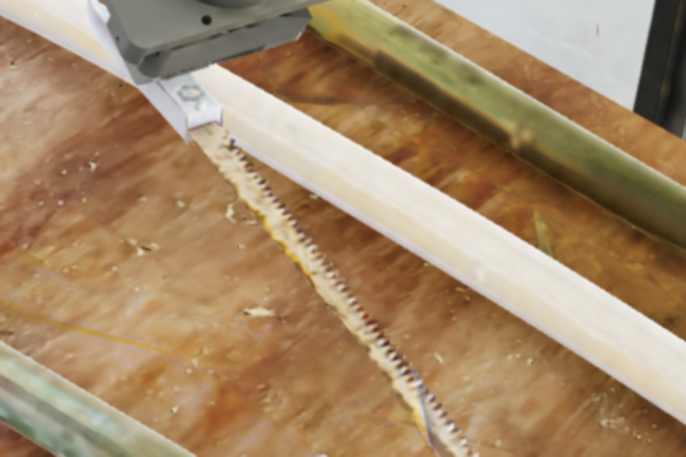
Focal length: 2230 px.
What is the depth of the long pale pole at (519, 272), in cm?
93.2
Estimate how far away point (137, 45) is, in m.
0.792
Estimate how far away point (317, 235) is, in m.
0.963
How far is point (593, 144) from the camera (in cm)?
98.2
